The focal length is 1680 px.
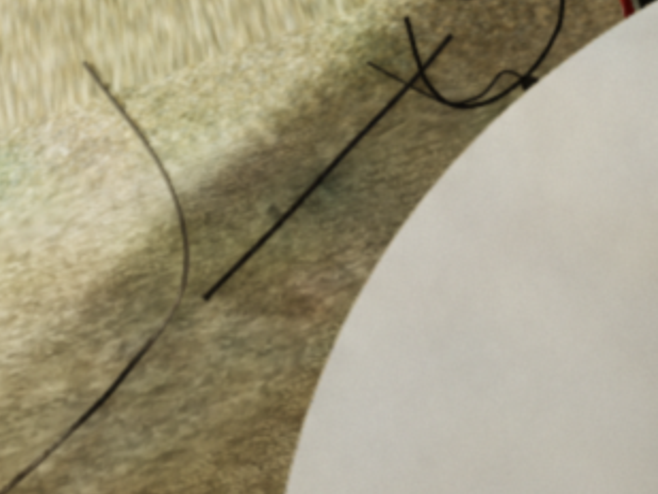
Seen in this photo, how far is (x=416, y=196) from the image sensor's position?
2566 millimetres

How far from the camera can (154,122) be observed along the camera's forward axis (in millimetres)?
2850

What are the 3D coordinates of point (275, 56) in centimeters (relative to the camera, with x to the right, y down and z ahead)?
(-9.1, -32.7, 287.4)

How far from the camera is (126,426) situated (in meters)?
2.435

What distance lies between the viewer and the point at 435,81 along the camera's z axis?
2.720 meters

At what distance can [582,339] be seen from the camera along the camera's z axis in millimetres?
1397

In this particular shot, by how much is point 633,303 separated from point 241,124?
1458 mm

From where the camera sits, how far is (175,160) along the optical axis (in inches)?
109.15

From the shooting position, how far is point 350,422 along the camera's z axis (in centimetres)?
141.1

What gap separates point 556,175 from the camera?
1.524 metres

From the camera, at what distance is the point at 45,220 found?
276.7cm

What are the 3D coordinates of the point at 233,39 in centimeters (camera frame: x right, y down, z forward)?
(-16.7, -36.4, 293.5)

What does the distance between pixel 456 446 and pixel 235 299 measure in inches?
47.17

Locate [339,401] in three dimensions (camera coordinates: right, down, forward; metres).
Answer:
(0.010, 0.130, 1.429)
